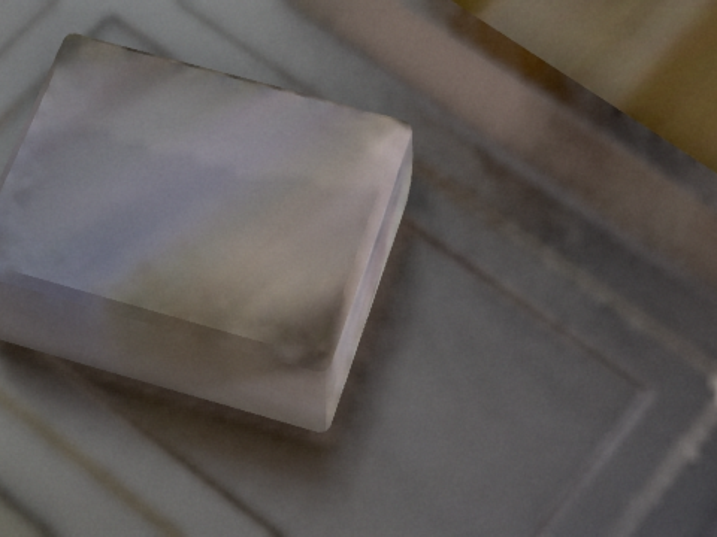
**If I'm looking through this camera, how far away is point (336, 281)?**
480 mm

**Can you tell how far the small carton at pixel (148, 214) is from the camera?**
488 mm

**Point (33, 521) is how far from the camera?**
495 mm

